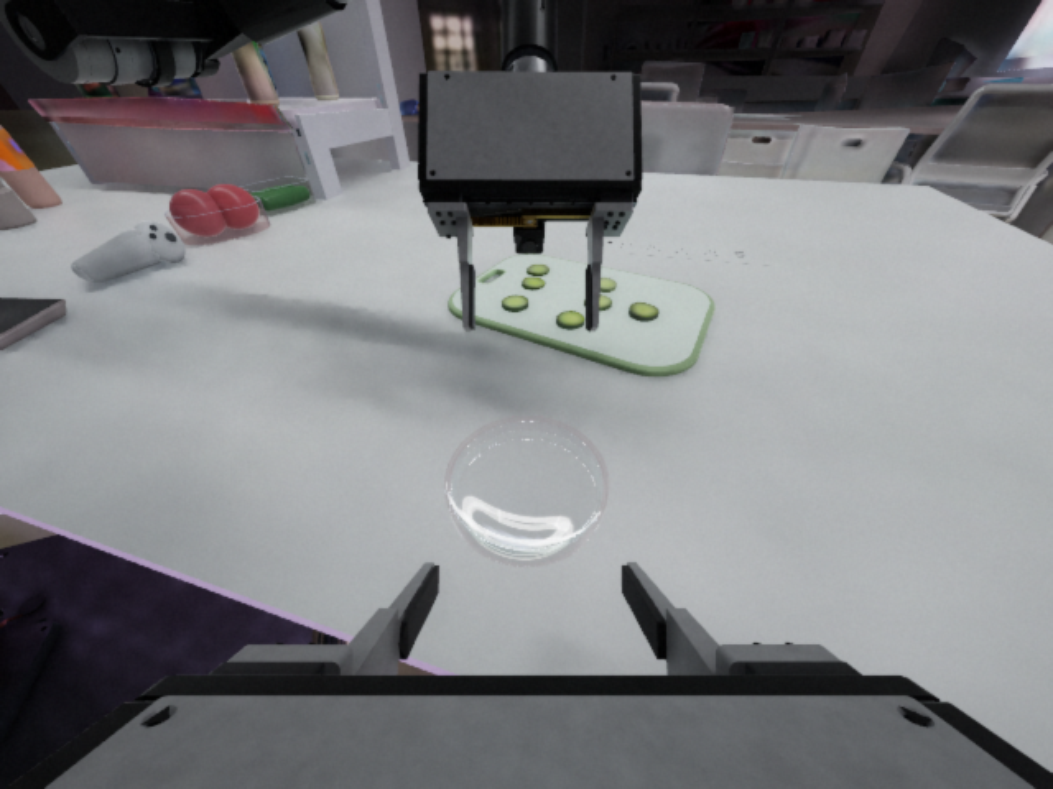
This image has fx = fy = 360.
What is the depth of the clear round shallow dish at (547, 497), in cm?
22.2
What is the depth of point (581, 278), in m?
0.48
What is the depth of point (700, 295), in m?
0.44
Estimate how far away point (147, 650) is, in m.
0.48
